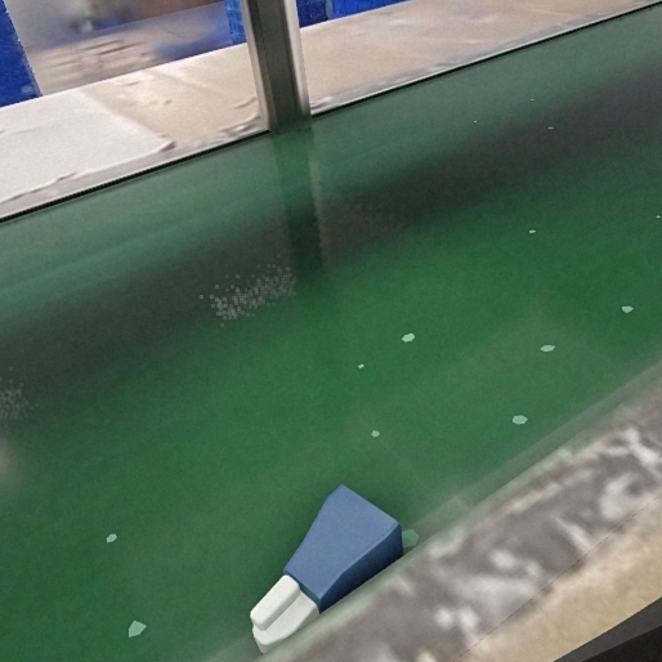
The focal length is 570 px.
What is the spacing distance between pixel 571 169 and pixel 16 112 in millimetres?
669

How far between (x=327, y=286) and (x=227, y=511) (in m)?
0.143

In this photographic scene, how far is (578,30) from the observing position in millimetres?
675

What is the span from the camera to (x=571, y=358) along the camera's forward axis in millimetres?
238

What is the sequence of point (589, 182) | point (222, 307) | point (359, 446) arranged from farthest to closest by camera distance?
1. point (589, 182)
2. point (222, 307)
3. point (359, 446)

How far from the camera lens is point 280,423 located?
22.8cm

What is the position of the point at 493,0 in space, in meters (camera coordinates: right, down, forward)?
(0.248, -0.505, 0.882)

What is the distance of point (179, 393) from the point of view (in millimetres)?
250

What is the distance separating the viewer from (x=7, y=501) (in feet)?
0.695

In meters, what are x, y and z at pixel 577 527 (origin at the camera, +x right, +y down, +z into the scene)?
(0.071, 0.057, 0.165)

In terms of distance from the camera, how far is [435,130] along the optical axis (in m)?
0.473

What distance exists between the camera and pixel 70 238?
0.394 m

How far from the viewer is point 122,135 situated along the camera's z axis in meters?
0.567

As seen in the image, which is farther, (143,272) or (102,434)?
(143,272)

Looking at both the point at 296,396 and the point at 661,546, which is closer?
the point at 661,546

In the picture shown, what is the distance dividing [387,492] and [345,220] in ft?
0.689

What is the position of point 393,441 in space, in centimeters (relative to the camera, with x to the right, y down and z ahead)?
(2.3, 4.2, 21.4)

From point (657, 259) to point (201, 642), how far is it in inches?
10.53

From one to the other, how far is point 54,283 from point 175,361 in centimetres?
13.0

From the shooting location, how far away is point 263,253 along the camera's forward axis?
0.343 meters

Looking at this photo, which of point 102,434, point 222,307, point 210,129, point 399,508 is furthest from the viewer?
point 210,129

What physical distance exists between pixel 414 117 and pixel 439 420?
1.194 ft

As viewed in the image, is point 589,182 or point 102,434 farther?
point 589,182
